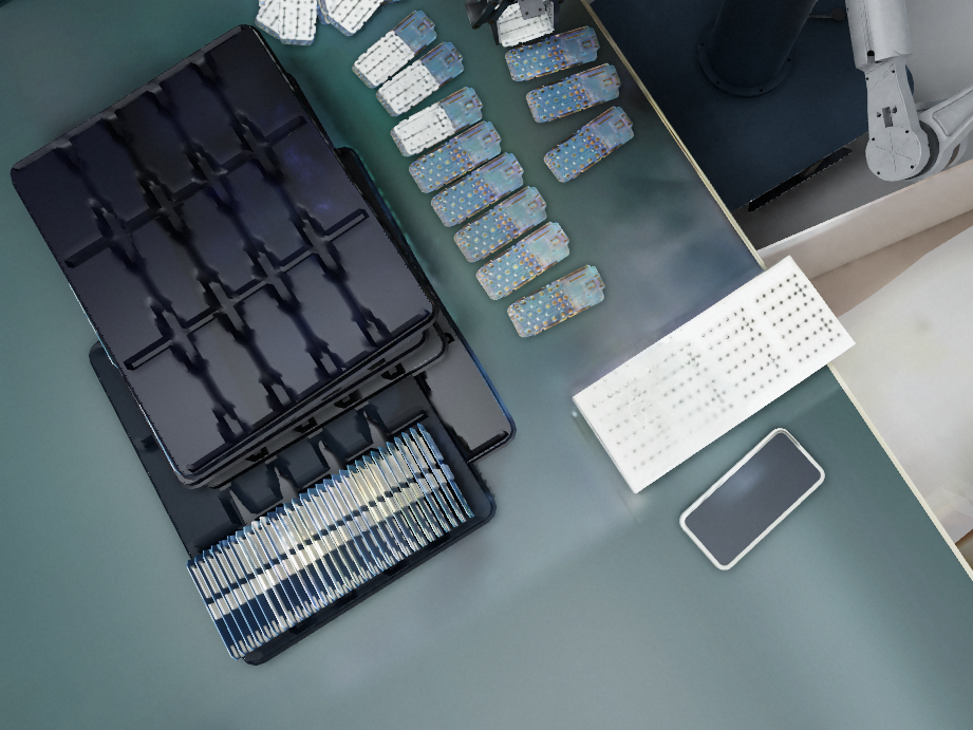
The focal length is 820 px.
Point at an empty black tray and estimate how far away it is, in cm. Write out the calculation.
Location: (287, 258)
Endpoints: (120, 99), (317, 402)
Apparent size = √((317 − 120)² + (402 − 99)²) = 361 px
Real size ≈ 43.9 cm
Distance = focal length × real size / apparent size = 820 × 43.9 / 361 = 99.7 cm
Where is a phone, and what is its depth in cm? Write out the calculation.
Location: (752, 493)
Endpoints: (699, 547), (805, 450)
Apparent size = √((805 − 699)² + (547 − 450)²) = 144 px
Real size ≈ 17.1 cm
Distance = focal length × real size / apparent size = 820 × 17.1 / 144 = 97.4 cm
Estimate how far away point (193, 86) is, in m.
0.980
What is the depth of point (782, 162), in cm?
162.6
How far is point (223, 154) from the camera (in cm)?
96.6
